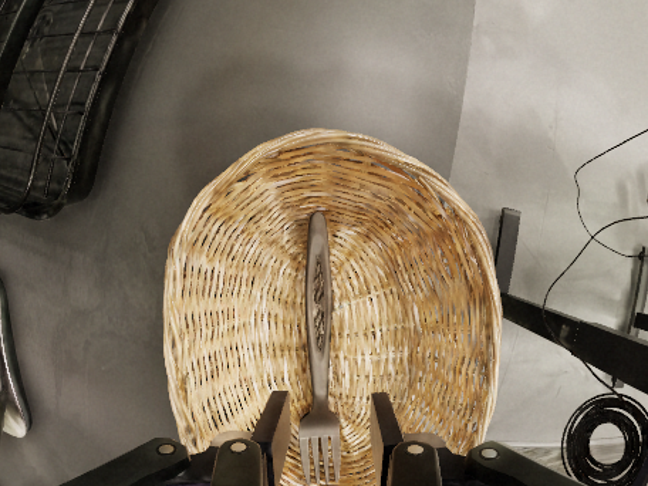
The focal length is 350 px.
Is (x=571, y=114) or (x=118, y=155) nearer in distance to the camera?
(x=118, y=155)

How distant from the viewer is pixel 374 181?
0.155 meters

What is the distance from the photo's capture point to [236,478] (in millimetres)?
66

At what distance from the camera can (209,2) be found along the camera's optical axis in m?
0.201

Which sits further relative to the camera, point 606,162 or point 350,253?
point 606,162

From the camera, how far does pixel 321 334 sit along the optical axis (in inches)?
7.23

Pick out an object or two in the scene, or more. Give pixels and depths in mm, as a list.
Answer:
- black dish rack [22,34]: 84 mm
- utensil [317,267]: 183 mm

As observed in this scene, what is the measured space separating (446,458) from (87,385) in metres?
0.258

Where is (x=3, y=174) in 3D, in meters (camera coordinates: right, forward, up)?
(-0.255, 0.193, 0.055)

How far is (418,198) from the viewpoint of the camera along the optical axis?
5.90 inches

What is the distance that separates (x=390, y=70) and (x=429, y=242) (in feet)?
0.367

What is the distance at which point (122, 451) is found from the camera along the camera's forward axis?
212 mm

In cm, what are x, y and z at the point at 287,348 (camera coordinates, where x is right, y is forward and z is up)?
(-2.1, 19.8, -6.2)

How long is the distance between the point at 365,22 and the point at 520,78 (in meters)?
1.161

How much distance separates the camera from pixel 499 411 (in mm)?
1061

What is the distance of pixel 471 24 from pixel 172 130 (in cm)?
21.3

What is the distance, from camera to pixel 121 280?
0.682ft

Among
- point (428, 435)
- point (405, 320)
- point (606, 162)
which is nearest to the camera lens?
point (428, 435)
